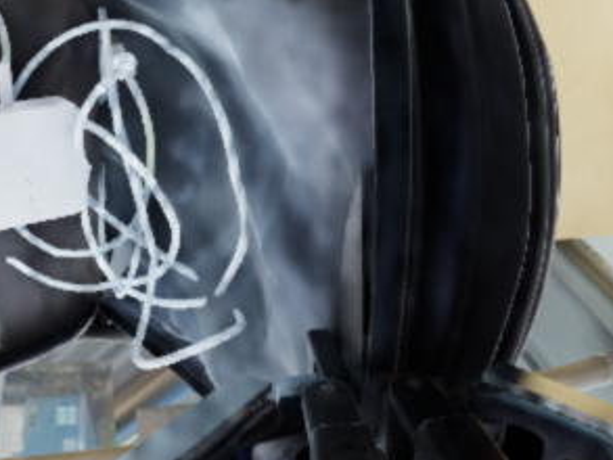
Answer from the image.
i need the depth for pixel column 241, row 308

22.9 cm.

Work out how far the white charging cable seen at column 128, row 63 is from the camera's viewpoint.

20.2 cm.

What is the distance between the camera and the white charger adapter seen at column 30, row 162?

21.4 cm.

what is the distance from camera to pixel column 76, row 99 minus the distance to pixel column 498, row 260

14.8 cm.

